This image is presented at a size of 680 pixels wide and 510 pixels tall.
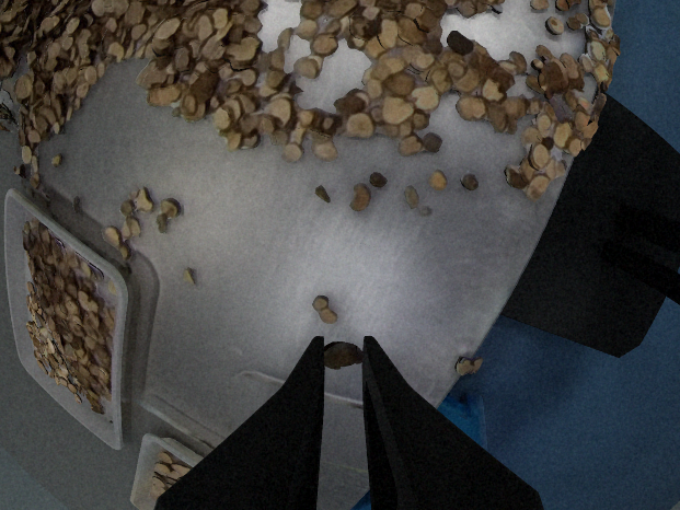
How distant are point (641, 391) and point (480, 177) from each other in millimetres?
1681

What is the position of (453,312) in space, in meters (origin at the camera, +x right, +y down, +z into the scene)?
(0.076, 0.038, 0.210)

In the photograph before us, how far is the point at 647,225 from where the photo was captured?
1.621 ft

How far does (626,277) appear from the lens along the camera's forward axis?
0.646 m

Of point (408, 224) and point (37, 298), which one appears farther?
point (37, 298)

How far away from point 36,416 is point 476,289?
727 mm

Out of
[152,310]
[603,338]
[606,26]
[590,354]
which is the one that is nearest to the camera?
[606,26]

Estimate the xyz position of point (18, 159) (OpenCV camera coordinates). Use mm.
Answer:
(-350, -104, 228)

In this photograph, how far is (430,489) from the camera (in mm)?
39

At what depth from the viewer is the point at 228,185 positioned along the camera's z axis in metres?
0.206

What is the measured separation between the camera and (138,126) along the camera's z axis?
20.2 cm

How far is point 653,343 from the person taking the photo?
925mm

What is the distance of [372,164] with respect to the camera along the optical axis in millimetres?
191

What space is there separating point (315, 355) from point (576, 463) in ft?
6.259

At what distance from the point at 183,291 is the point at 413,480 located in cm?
23.3

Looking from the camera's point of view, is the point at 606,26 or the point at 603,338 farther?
the point at 603,338

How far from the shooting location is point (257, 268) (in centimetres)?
22.0

